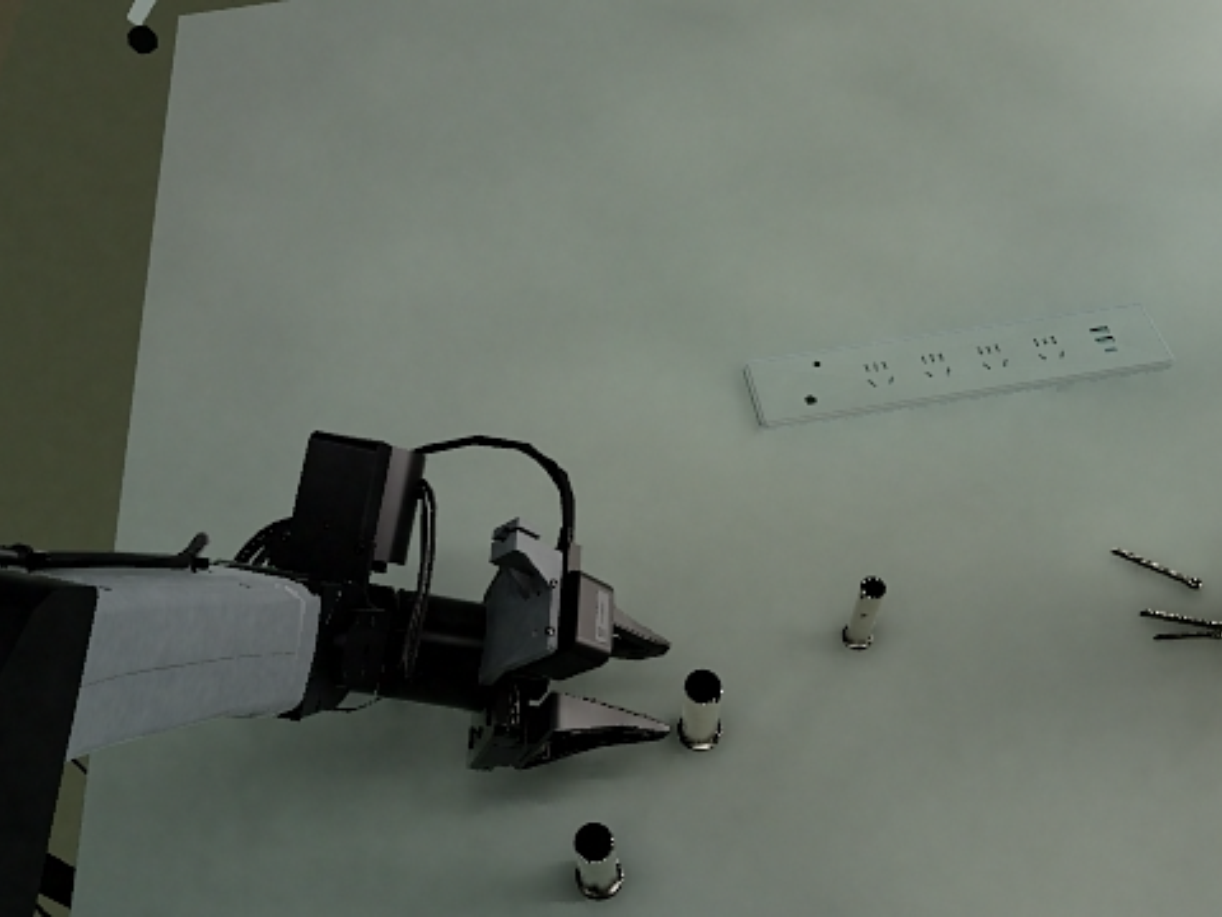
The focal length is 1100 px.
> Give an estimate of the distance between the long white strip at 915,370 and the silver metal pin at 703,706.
32.3cm
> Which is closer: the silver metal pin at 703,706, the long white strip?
the silver metal pin
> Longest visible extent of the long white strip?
29.6cm
